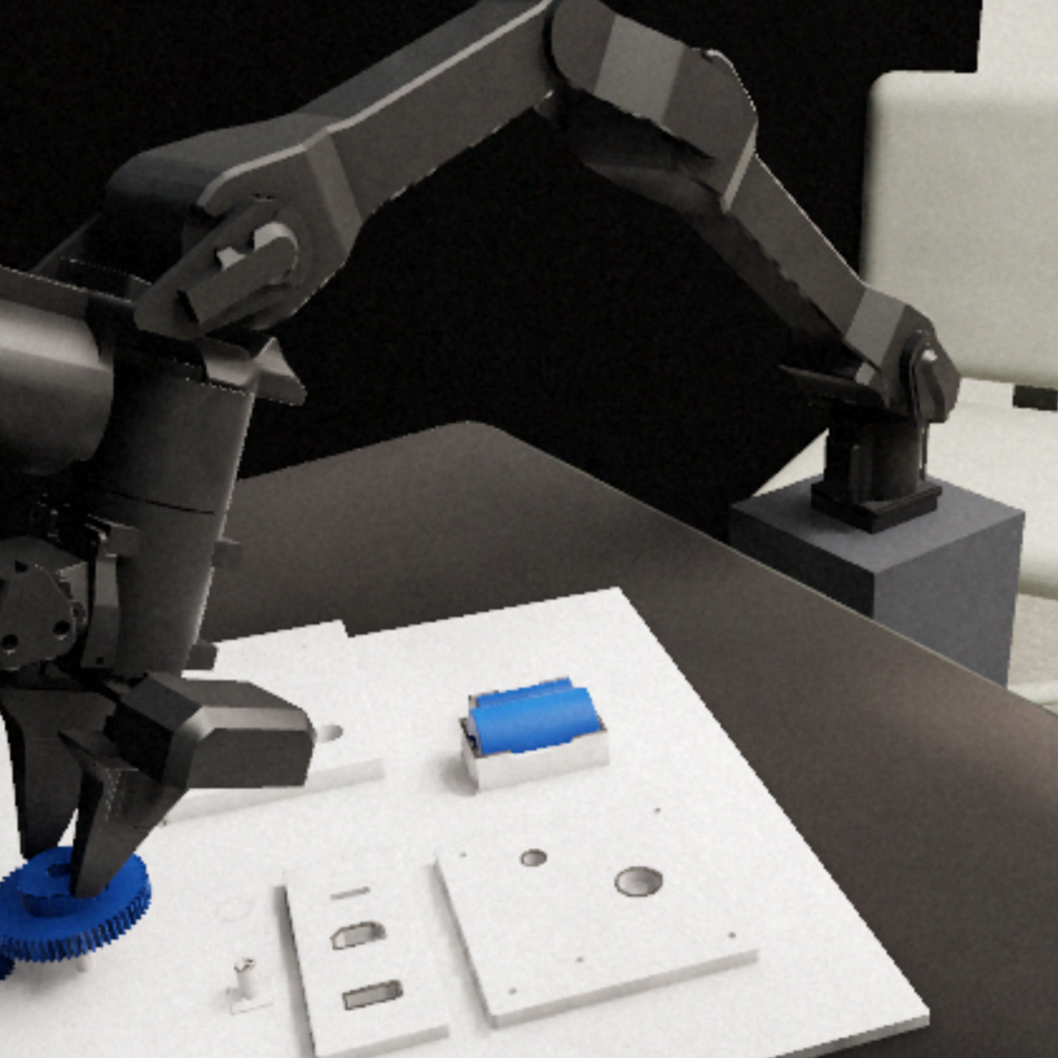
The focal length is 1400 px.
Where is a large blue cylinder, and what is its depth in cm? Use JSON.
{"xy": [540, 719], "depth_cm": 66.7}
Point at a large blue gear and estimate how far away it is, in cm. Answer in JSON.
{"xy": [18, 905], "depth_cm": 54.8}
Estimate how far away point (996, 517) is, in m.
0.93
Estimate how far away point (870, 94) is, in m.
1.97
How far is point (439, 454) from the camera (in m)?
1.07
